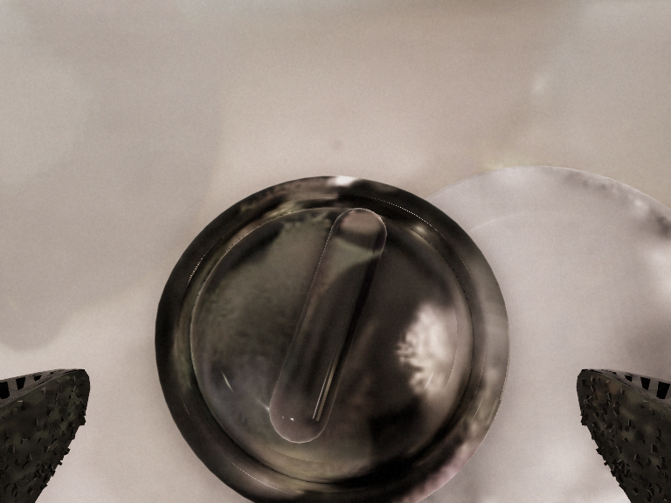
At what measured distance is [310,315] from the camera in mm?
111

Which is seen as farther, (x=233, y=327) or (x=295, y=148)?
(x=295, y=148)

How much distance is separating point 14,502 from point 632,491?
0.100 meters

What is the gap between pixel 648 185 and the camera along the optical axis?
156 millimetres

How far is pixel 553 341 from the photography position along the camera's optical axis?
14.3cm

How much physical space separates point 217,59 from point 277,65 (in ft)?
0.061

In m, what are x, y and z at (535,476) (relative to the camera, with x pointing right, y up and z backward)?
(0.048, -0.054, -0.133)

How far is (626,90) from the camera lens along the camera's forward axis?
164mm

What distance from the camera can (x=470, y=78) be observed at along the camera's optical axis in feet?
0.543

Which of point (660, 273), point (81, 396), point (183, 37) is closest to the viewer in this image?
point (81, 396)

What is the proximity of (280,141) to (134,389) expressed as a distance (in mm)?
78

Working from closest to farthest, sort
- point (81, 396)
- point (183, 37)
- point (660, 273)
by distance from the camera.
point (81, 396) < point (660, 273) < point (183, 37)

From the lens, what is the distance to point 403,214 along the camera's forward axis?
131 millimetres

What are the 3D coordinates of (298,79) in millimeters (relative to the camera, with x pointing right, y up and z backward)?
(-11, 52, -165)

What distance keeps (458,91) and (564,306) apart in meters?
0.069

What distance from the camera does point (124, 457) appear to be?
0.441 feet

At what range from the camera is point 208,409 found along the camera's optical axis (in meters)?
0.124

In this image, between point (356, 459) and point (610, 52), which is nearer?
point (356, 459)

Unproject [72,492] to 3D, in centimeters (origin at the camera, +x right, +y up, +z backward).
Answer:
(-6.3, -5.8, -13.2)

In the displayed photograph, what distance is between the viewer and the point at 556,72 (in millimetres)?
166

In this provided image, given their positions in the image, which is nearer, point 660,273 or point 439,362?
point 439,362

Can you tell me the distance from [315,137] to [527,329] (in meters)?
0.079
